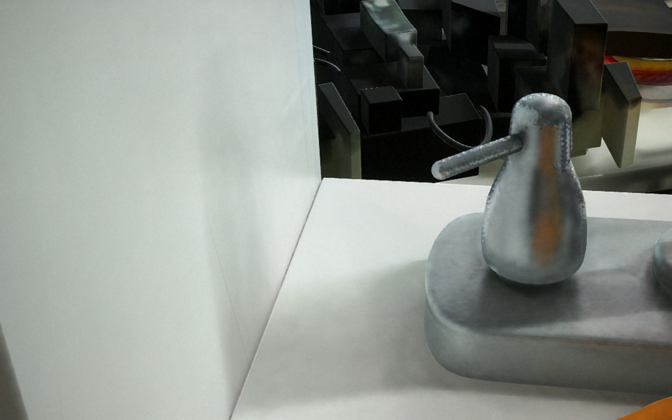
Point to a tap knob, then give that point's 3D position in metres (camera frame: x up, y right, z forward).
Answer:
(527,213), at (-0.001, 0.048, 0.238)

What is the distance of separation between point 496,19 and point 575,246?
0.773m

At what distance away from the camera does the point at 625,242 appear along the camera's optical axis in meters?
0.268

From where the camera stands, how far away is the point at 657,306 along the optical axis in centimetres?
24.3

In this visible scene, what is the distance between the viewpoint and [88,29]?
149mm

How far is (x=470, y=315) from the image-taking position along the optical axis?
0.243 m

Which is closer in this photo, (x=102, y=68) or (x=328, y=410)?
(x=102, y=68)

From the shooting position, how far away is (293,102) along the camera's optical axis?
289 mm

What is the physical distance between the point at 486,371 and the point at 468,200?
3.48 inches

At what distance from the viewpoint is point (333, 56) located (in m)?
0.909

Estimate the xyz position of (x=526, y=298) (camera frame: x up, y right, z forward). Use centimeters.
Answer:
(-2.3, 5.0, 24.8)

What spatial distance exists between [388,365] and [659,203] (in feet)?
0.387

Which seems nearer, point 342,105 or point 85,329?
point 85,329

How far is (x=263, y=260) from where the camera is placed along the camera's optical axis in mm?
265

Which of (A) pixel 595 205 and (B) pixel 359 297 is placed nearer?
(B) pixel 359 297

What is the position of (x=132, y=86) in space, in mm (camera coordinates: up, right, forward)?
(22, -36, 167)

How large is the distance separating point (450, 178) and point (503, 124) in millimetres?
93

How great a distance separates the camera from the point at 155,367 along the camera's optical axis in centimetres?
18.7
